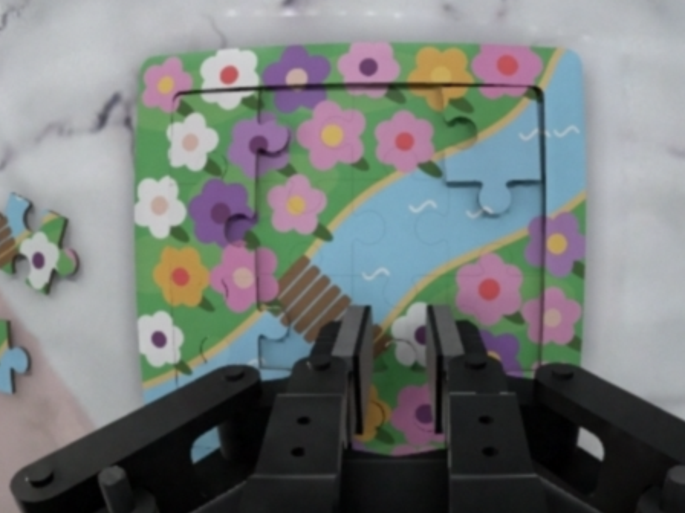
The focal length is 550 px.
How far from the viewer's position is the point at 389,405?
170 millimetres

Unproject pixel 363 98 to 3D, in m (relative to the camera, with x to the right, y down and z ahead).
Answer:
(0.006, -0.050, 0.168)

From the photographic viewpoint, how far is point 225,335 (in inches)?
6.89

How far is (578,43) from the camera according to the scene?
16.2 centimetres

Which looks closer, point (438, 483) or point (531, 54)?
point (438, 483)

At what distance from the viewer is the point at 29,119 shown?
0.186 metres

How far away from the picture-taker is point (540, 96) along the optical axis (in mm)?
161

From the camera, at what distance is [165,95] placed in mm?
173

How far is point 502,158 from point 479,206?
0.056ft

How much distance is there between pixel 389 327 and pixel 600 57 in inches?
4.56

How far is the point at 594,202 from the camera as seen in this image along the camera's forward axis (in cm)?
16.5

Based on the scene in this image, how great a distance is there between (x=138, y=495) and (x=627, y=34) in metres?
0.194

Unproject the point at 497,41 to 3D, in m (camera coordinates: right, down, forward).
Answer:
(0.050, -0.071, 0.166)

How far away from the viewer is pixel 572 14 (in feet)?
0.530

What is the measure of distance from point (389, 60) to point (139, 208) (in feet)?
0.313

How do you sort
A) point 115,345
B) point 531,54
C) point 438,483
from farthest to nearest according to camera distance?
point 115,345
point 531,54
point 438,483

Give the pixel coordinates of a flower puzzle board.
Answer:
(360, 151)

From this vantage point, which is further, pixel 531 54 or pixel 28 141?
pixel 28 141
